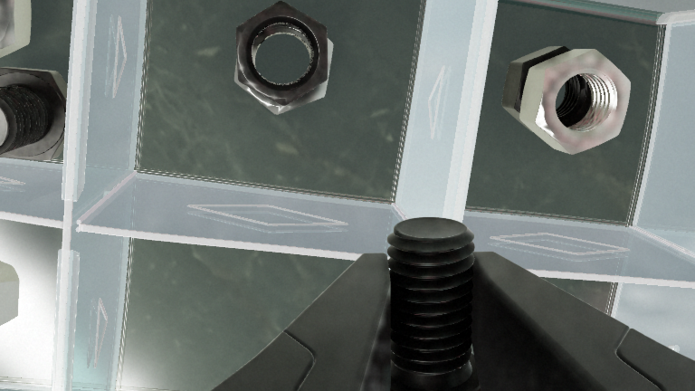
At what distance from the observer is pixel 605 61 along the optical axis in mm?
157

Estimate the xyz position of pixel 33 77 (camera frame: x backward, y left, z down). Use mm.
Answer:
(-155, 76, -28)

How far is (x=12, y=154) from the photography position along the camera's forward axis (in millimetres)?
158

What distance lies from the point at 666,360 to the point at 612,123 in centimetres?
10.8

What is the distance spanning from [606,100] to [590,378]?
118 mm

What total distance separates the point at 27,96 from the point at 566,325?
128 millimetres

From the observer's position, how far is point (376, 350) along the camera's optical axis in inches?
2.93

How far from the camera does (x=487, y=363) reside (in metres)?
0.092

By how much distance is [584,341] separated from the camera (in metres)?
0.069

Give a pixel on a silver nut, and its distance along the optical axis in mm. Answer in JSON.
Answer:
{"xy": [602, 80], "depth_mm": 159}

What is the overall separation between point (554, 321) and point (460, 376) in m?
0.031

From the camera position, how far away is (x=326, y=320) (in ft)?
0.251

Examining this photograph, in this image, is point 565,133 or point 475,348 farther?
point 565,133

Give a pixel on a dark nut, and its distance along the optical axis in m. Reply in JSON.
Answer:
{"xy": [248, 74], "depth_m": 0.147}

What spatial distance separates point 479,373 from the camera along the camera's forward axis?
0.097 metres

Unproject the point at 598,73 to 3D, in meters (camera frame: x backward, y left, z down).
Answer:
(-0.158, -0.062, -0.030)

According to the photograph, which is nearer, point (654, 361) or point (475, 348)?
point (654, 361)

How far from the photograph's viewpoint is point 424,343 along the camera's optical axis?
99 millimetres

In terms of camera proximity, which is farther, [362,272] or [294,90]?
[294,90]
